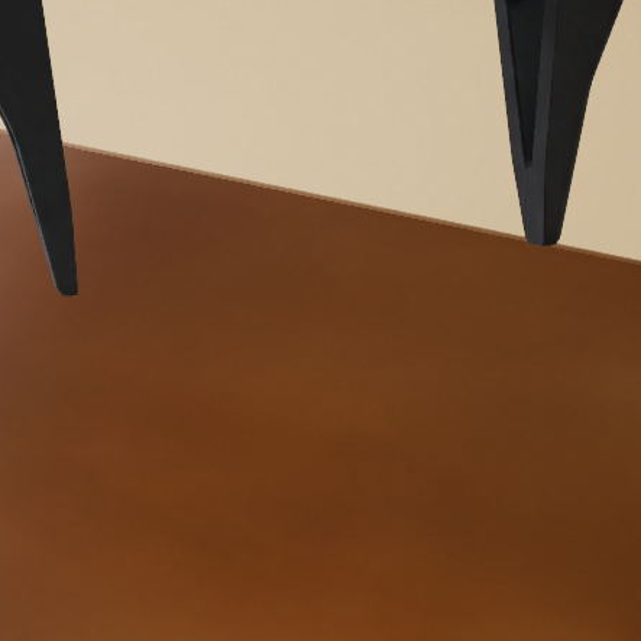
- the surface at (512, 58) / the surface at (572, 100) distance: 1.2 inches
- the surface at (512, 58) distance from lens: 18.7 inches
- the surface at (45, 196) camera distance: 17.3 inches
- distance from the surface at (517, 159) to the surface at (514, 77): 0.6 inches
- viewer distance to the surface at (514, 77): 18.7 inches
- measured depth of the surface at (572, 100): 17.7 inches
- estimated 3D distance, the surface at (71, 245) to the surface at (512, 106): 3.7 inches
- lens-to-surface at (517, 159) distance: 18.7 inches
